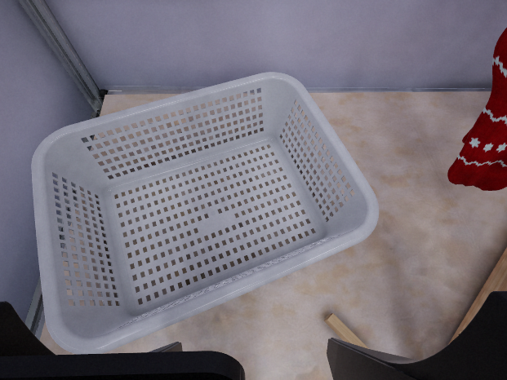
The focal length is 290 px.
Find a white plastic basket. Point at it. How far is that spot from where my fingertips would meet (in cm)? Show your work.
Where the fingertips would meet: at (255, 347), depth ≈ 14.7 cm
White plastic basket: at (108, 326), depth ≈ 29.6 cm
Forward = object depth - fingertip depth = 29.6 - 14.7 = 14.9 cm
Right of the fingertips ≈ -15.4 cm
Down from the fingertips ≈ 5.7 cm
Straight-line distance = √(forward² + right² + down²) = √(14.9² + (-15.4)² + 5.7²) = 22.2 cm
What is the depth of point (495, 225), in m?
0.43
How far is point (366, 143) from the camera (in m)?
0.49
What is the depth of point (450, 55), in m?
0.51
